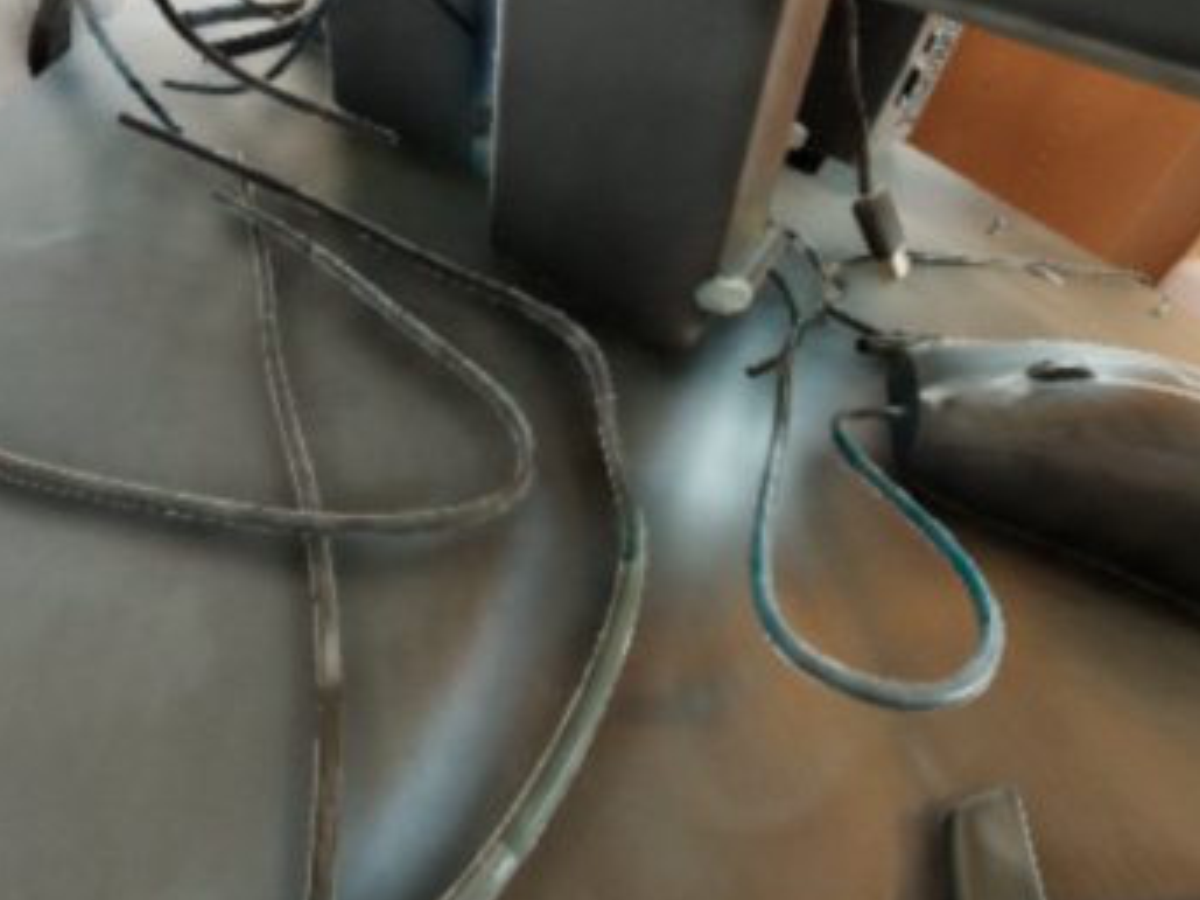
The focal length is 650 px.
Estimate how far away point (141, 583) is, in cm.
8.5
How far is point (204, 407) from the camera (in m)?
0.11
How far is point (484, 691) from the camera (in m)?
0.09
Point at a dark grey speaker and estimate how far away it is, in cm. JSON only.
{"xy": [659, 36], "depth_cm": 13.4}
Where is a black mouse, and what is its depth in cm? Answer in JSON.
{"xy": [1187, 488], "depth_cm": 13.3}
